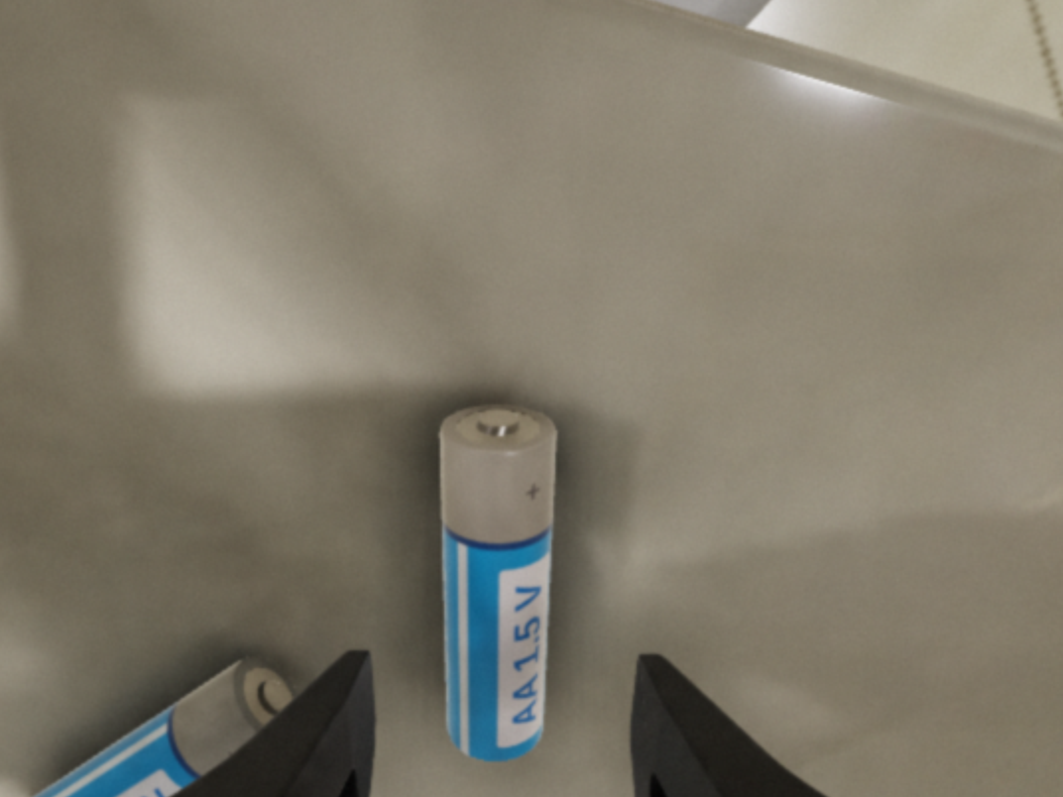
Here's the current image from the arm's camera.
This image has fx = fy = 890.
**how wide is the blue battery located at x=490, y=542, more than 3 cm? (yes/no)**
No.

